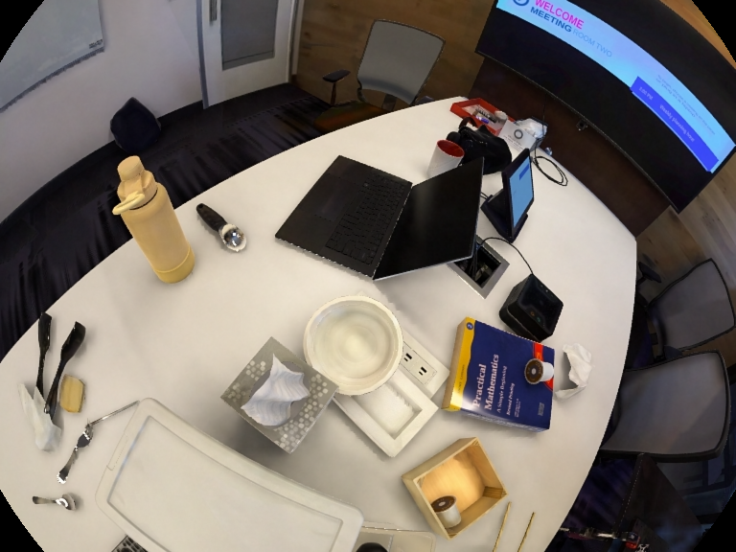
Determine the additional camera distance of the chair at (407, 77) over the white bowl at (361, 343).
My estimate is 92.9 cm.
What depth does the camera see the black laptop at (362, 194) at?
That's 71.3 cm.
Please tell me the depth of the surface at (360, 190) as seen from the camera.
72.0 cm from the camera.
